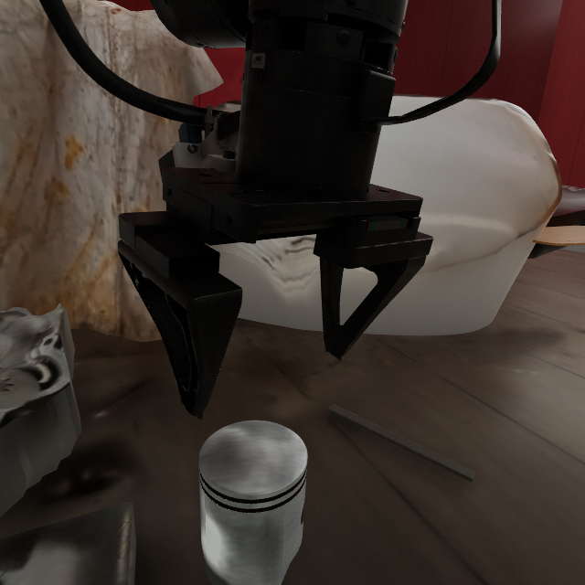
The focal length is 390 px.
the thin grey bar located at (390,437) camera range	35.3 cm.
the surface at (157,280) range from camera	13.2 cm.
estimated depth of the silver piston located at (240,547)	21.4 cm.
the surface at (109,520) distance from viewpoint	23.4 cm.
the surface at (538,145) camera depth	50.1 cm.
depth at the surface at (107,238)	48.1 cm.
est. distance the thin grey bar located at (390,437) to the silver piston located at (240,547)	18.1 cm.
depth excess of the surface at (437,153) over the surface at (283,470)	26.2 cm.
